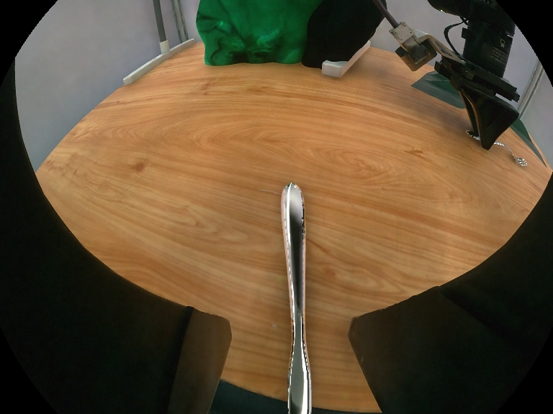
For my depth test, please say which of the point at 124,74 and the point at 96,207 is the farther object.
A. the point at 96,207
B. the point at 124,74
Answer: B.
Find the depth of the point at 359,177.
A. 0.038 m
B. 0.146 m
C. 0.074 m
Answer: B.
More than 0.06 m between the camera and the point at 145,344?
A. Yes
B. No
Answer: B.
Identify the one closer to the camera: the point at 302,57 or the point at 217,218.
A. the point at 302,57
B. the point at 217,218
Answer: B.
how about the point at 319,199, is it farther than 0.09 m from the camera
A. Yes
B. No
Answer: A.
How far apart are the point at 124,74 and the point at 96,207 in real space, point to point?
A. 0.769 m
B. 0.519 m
C. 0.351 m
D. 1.139 m
Answer: B.
Based on this photo, what's the distance between the point at 217,218 and the point at 319,199?
A. 0.033 m
B. 0.139 m
C. 0.284 m
D. 0.068 m
Answer: D.
